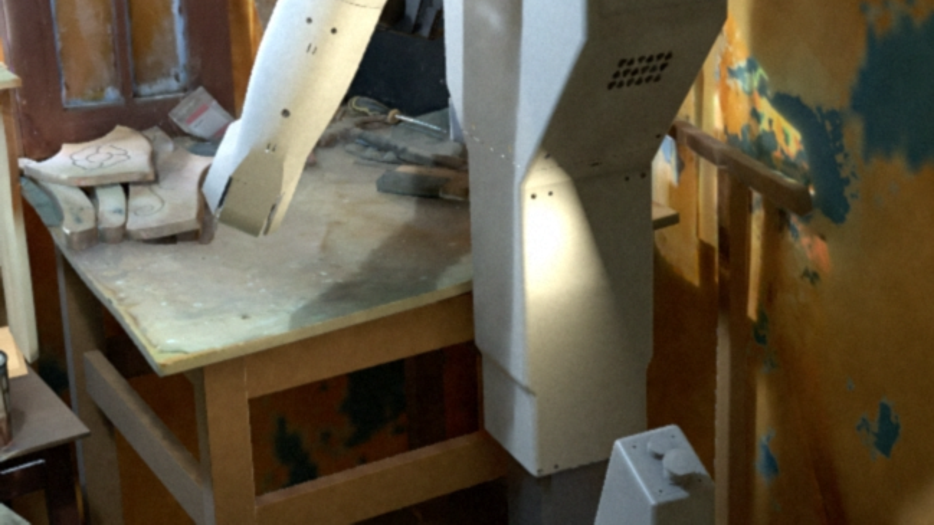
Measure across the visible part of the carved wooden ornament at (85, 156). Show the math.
Real size ≈ 15.8 cm
Edge pixels: (47, 160), (153, 151)
Size in pixels = √((153 − 47)² + (160 − 151)²) = 106 px
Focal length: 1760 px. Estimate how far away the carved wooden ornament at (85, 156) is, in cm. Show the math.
Depth = focal length × real size ÷ size in pixels = 1760 × 15.8 ÷ 106 = 262.3 cm
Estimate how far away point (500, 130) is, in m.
2.115
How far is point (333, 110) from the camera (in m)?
2.051
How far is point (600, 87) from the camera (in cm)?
196.8
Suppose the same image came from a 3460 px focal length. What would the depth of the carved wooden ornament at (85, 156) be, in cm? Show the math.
Depth = focal length × real size ÷ size in pixels = 3460 × 15.8 ÷ 106 = 515.7 cm
